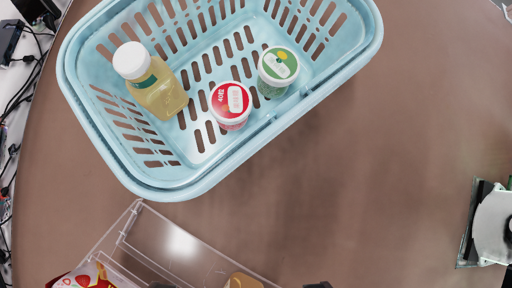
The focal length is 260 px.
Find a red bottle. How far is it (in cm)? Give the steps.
Position in the image: (235, 103)
Opposite edges: (213, 117), (250, 91)
Size in the image = √((250 − 213)² + (117 − 91)²) = 45 px
True size ≈ 5.5 cm
Depth = focal length × true size ÷ size in the image = 260 × 5.5 ÷ 45 = 31.8 cm
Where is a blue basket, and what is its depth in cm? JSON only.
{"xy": [234, 149], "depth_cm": 23.5}
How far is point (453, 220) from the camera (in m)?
0.408
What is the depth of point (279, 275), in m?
0.404
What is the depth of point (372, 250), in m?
0.406
